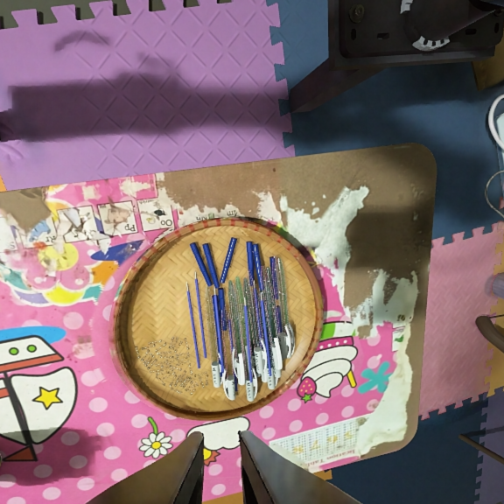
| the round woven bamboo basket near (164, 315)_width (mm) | 268 |
